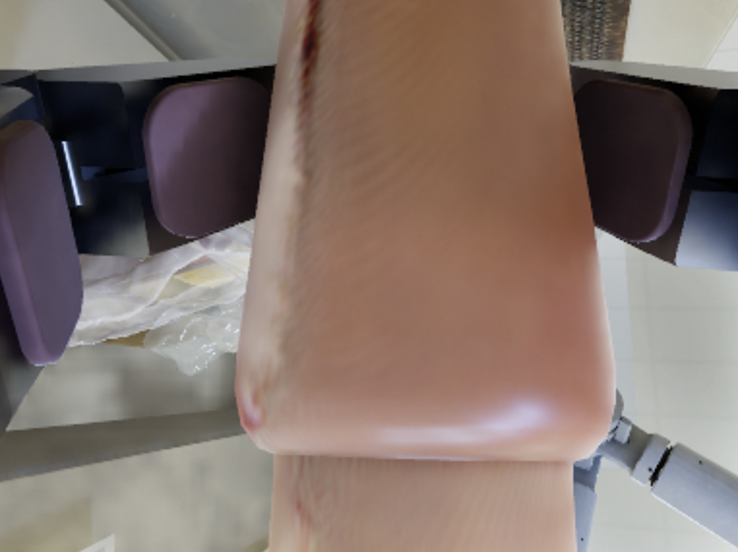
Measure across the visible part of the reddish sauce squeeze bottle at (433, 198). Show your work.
True span ≈ 5.8 cm
Endpoints: (257, 198), (588, 198)
Span in pixels = 588 − 257 = 331 px
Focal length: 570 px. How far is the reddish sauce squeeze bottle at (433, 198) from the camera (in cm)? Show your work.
Depth = focal length × true span / span in pixels = 570 × 5.8 / 331 = 10.0 cm
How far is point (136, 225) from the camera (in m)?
0.11
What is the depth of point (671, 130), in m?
0.10
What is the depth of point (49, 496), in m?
0.33
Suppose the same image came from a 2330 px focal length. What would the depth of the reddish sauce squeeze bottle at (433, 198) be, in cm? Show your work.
Depth = focal length × true span / span in pixels = 2330 × 5.8 / 331 = 40.8 cm
